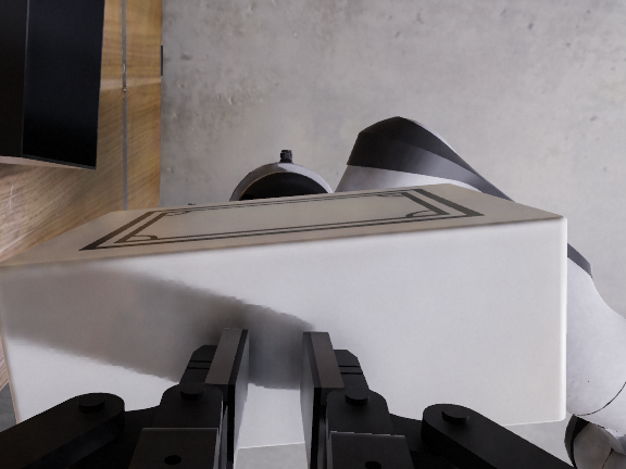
### closer one? point (586, 110) / point (391, 315)
Point (391, 315) is in front.

### closer one? point (572, 179) / point (221, 395)
Point (221, 395) is in front.

### closer one? point (621, 208) / point (104, 258)
Point (104, 258) is in front.

### Distance from point (391, 315) to point (572, 179)?
Looks like 970 mm.

### Point (243, 235) is how far from the camera?
Approximately 172 mm.

### Please estimate how far point (243, 235) lies from point (104, 258).
roughly 41 mm

### Between point (621, 208) and point (586, 110), what's the distance?
194 mm

